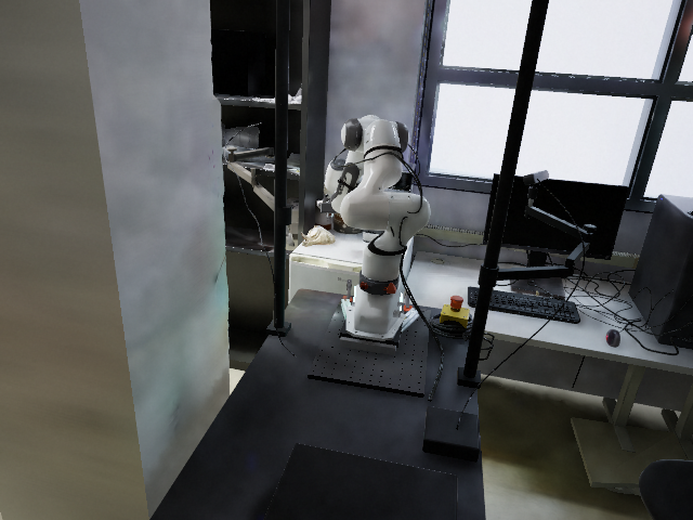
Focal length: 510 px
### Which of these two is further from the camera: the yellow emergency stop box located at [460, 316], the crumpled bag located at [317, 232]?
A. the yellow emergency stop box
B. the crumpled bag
B. the crumpled bag

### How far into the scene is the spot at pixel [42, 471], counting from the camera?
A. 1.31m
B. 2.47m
A. 1.31m

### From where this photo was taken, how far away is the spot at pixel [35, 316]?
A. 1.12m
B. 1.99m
A. 1.12m

